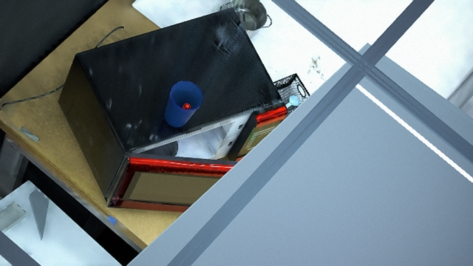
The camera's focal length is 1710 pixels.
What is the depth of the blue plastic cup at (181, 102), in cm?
456.0
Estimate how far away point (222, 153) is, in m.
4.71
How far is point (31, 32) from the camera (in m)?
4.60
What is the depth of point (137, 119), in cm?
442.1
